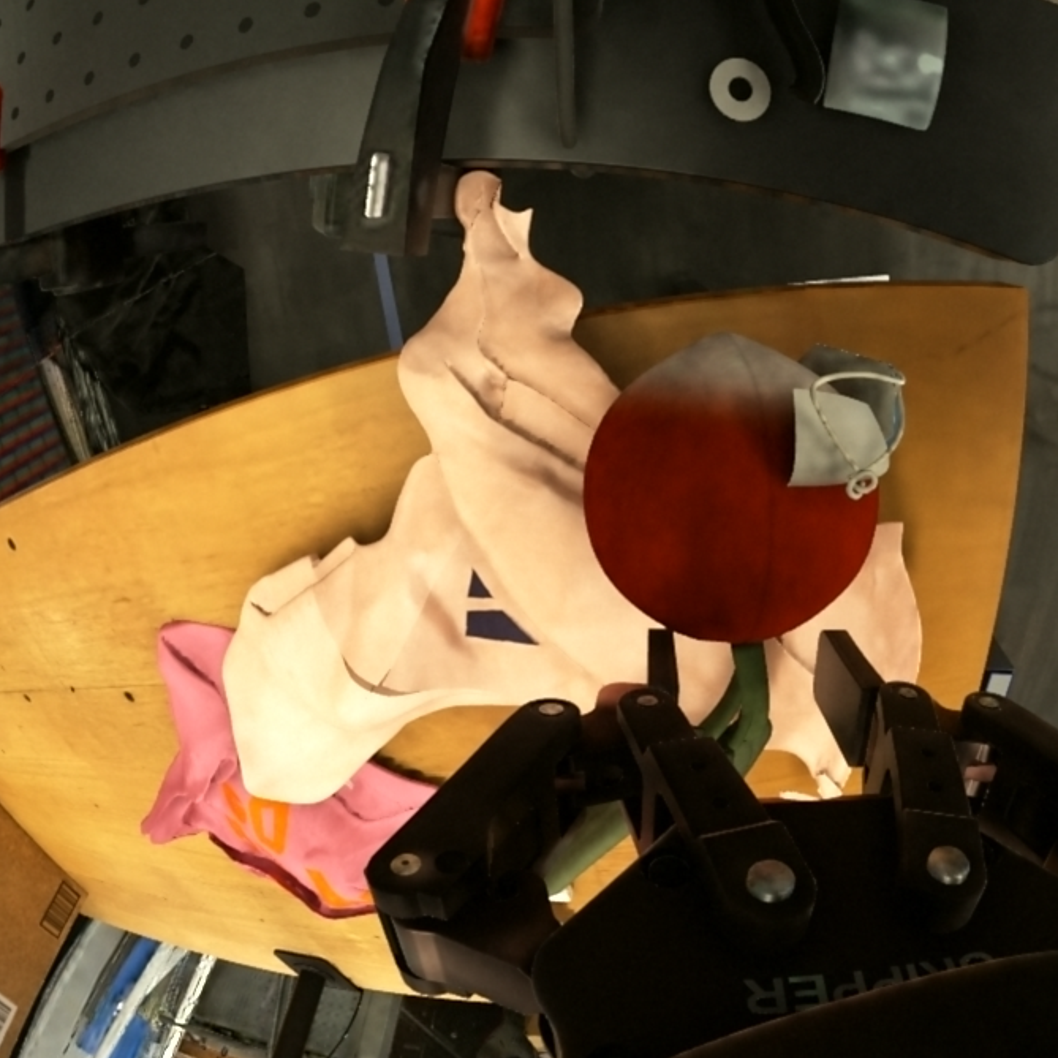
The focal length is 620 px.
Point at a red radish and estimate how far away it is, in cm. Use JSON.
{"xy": [747, 486], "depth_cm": 12.2}
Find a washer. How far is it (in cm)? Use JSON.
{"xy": [756, 73], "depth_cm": 13.6}
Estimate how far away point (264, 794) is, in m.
0.27
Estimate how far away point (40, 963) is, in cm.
44.2
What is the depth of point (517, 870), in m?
0.09
